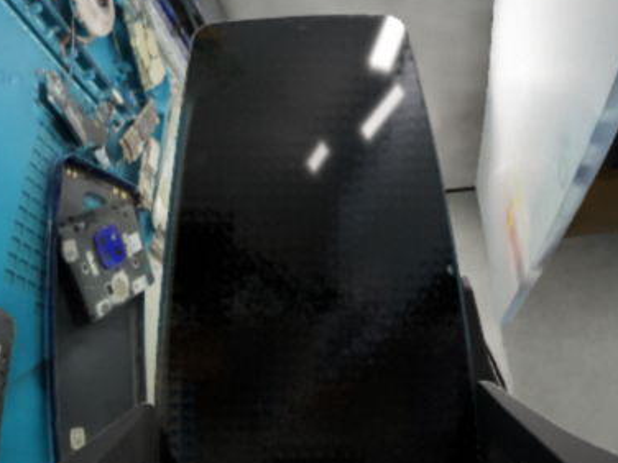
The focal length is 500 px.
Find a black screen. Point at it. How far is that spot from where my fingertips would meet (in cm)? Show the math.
Where the fingertips would meet: pixel (314, 417), depth ≈ 11.3 cm
Black screen: pixel (342, 229), depth ≈ 12.8 cm
Forward = object depth - fingertip depth = 12.8 - 11.3 = 1.5 cm
Right of the fingertips ≈ 0.8 cm
Down from the fingertips ≈ -4.5 cm
Total distance = sqrt(forward^2 + right^2 + down^2) = sqrt(1.5^2 + 0.8^2 + (-4.5)^2) = 4.8 cm
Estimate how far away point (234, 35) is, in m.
0.162
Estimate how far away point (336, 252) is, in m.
0.125
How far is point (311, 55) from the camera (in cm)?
15.5
